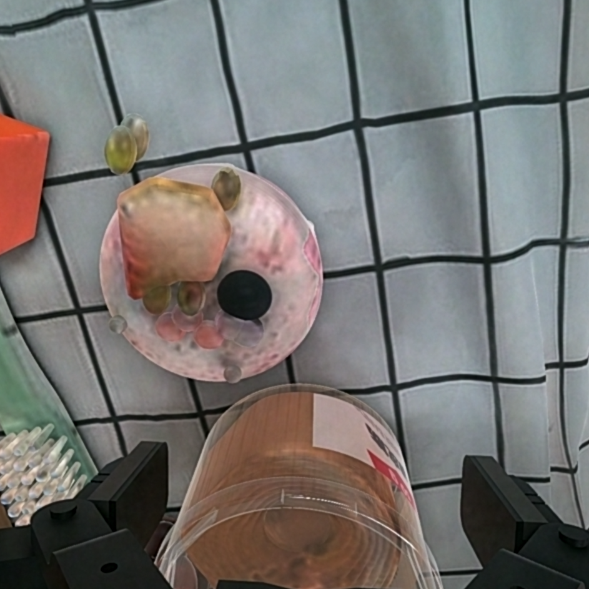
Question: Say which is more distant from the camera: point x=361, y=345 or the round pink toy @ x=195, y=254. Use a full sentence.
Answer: Comparing how far point x=361, y=345 and the round pink toy @ x=195, y=254 are from the camera, the farther is point x=361, y=345.

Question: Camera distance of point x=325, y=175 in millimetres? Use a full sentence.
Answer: In camera coordinates, point x=325, y=175 has a depth of 165 millimetres.

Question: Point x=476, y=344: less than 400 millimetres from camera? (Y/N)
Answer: Y

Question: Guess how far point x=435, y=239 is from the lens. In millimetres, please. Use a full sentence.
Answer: Relative to the camera, point x=435, y=239 sits at a depth of 169 millimetres.

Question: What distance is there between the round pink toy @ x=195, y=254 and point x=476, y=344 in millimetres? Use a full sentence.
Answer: The straight-line distance between the round pink toy @ x=195, y=254 and point x=476, y=344 is 110 millimetres.

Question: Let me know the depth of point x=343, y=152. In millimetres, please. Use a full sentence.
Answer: From where the picture was taken, point x=343, y=152 is about 162 millimetres away.

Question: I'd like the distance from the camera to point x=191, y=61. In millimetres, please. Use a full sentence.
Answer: From the viewpoint of this photo, point x=191, y=61 is 156 millimetres away.

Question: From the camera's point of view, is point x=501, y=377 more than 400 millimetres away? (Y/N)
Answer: N

